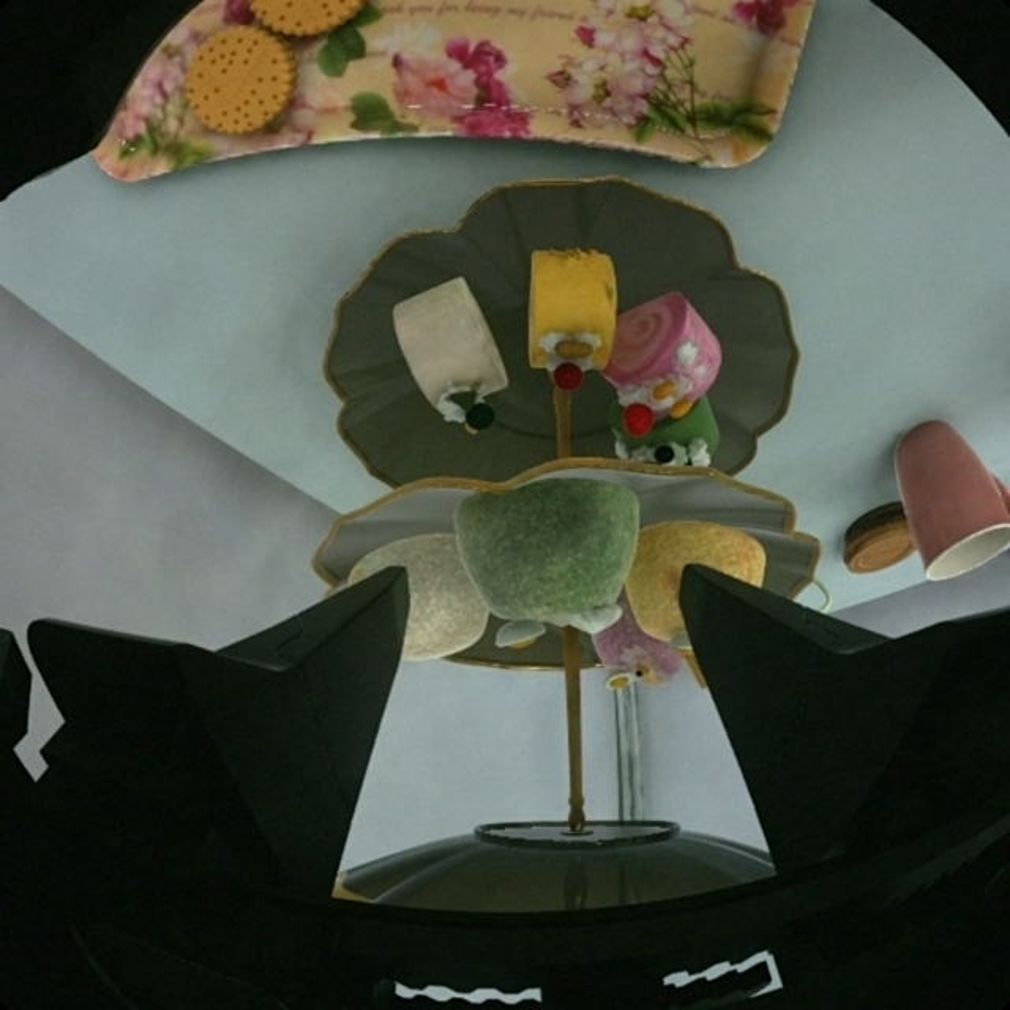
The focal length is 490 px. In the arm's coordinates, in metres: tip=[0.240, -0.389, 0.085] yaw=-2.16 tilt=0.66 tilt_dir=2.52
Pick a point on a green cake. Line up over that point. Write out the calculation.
Green cake: at (523, 562)
Going straight down, the gripper lands at: (546, 525)
Error right in the picture ~ -0.006 m
Error up in the picture ~ -0.006 m
Picture right, in the arm's axes = (cos(yaw), sin(yaw)) = (cos(-2.16), sin(-2.16)) = (-0.556, -0.831)
Picture up, in the arm's axes = (-sin(yaw), cos(yaw)) = (0.831, -0.556)
Move = error right * picture right + error up * picture up = -0.006 * (-0.556, -0.831) + (-0.006) * (0.831, -0.556) = (-0.002, 0.008) m
Goal = tip + move = (0.240, -0.389) + (-0.002, 0.008) = (0.238, -0.381) m
Distance to move = sqrt((-0.002)**2 + 0.008**2) = 0.008 m
Lined up to begin with (within 0.02 m)? 0.008 < 0.02, so yes
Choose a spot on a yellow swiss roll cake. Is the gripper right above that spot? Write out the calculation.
Yellow swiss roll cake: at (556, 325)
Going straight down, the gripper lands at: (546, 525)
Error right in the picture ~ 0.007 m
Error up in the picture ~ -0.012 m (measured parallel to the ground, though from here the point appears above the landing spot)
Picture right, in the arm's axes = (cos(yaw), sin(yaw)) = (cos(-2.16), sin(-2.16)) = (-0.556, -0.831)
Picture up, in the arm's axes = (-sin(yaw), cos(yaw)) = (0.831, -0.556)
Move = error right * picture right + error up * picture up = 0.007 * (-0.556, -0.831) + (-0.012) * (0.831, -0.556) = (-0.014, 0.001) m
Goal = tip + move = (0.240, -0.389) + (-0.014, 0.001) = (0.226, -0.388) m
Distance to move = sqrt((-0.014)**2 + 0.001**2) = 0.014 m
Lined up (within 0.02 m)? 0.014 < 0.02, so yes
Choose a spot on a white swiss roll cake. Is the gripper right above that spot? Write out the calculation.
White swiss roll cake: at (469, 371)
Going straight down, the gripper lands at: (546, 525)
Error right in the picture ~ -0.029 m
Error up in the picture ~ -0.035 m (measured parallel to the ground, though from here the point appears above the landing spot)
Picture right, in the arm's axes = (cos(yaw), sin(yaw)) = (cos(-2.16), sin(-2.16)) = (-0.556, -0.831)
Picture up, in the arm's axes = (-sin(yaw), cos(yaw)) = (0.831, -0.556)
Move = error right * picture right + error up * picture up = -0.029 * (-0.556, -0.831) + (-0.035) * (0.831, -0.556) = (-0.013, 0.044) m
Goal = tip + move = (0.240, -0.389) + (-0.013, 0.044) = (0.227, -0.345) m
Distance to move = sqrt((-0.013)**2 + 0.044**2) = 0.046 m
Lined up (within 0.02 m)? 0.046 >= 0.02, so no
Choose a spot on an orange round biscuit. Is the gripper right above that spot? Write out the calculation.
Orange round biscuit: at (231, 87)
Going straight down, the gripper lands at: (546, 525)
Error right in the picture ~ -0.121 m
Error up in the picture ~ 0.093 m
Picture right, in the arm's axes = (cos(yaw), sin(yaw)) = (cos(-2.16), sin(-2.16)) = (-0.556, -0.831)
Picture up, in the arm's axes = (-sin(yaw), cos(yaw)) = (0.831, -0.556)
Move = error right * picture right + error up * picture up = -0.121 * (-0.556, -0.831) + 0.093 * (0.831, -0.556) = (0.145, 0.049) m
Goal = tip + move = (0.240, -0.389) + (0.145, 0.049) = (0.385, -0.340) m
Distance to move = sqrt(0.145**2 + 0.049**2) = 0.153 m
Lined up (within 0.02 m)? 0.153 >= 0.02, so no
